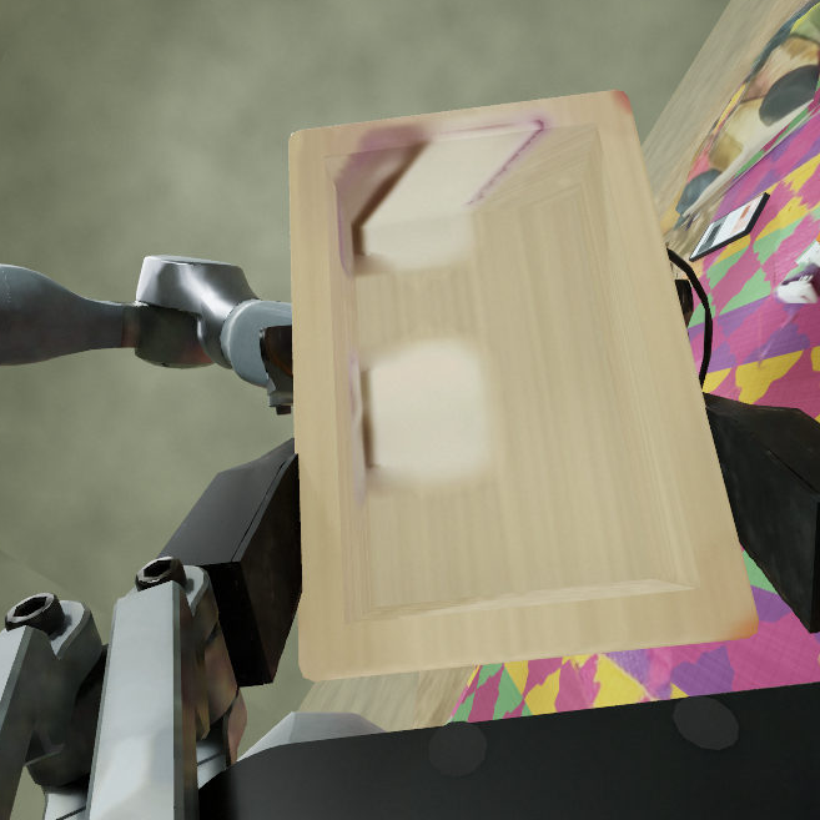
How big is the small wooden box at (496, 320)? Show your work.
True span ~ 10.7 cm
Edge pixels: (475, 107), (530, 660)
Apparent span = sqrt((530 - 475)**2 + (660 - 107)**2) = 556 px
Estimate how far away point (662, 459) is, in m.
0.11
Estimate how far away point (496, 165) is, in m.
0.14
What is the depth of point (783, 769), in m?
0.04
